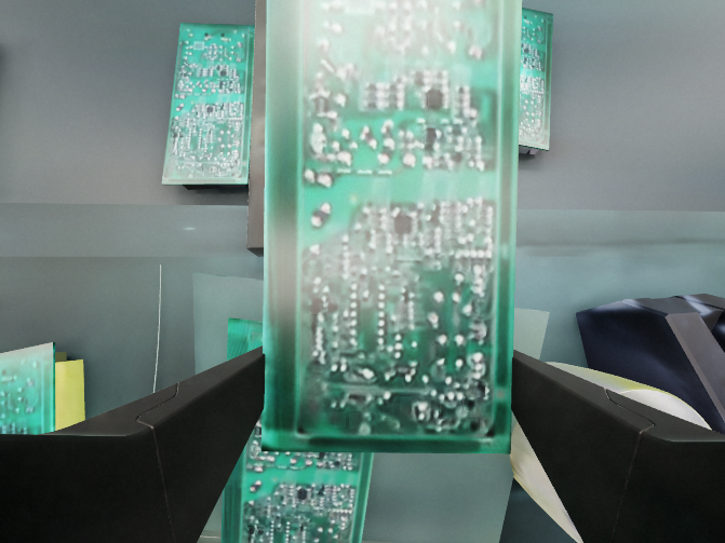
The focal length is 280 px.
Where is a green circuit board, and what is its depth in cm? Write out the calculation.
Location: (359, 360)
Edge pixels: (264, 204), (516, 207)
Apparent size = sqrt((516 - 264)^2 + (207 - 204)^2) = 252 px
Real size: about 8.3 cm
Distance = focal length * real size / apparent size = 280 * 8.3 / 252 = 9.2 cm
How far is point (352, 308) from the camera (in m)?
0.09
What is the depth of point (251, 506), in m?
0.16
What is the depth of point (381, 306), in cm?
9.1
